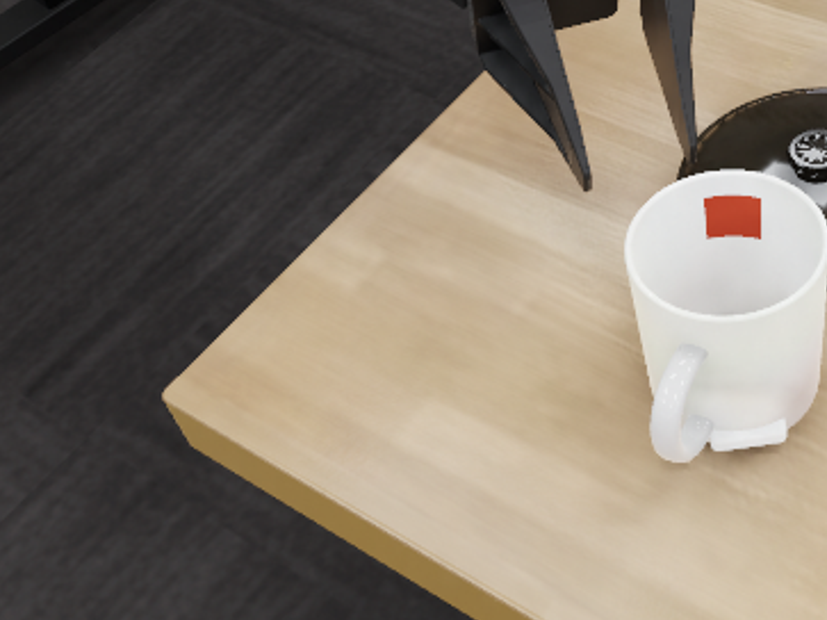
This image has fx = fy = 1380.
1. Please tell me how long the white cup is. (in centimetres) Answer in JSON.
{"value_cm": 10.4}
2. Is the white cup small enough across to fit a 3 centimeters opening? Answer in JSON.
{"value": false}
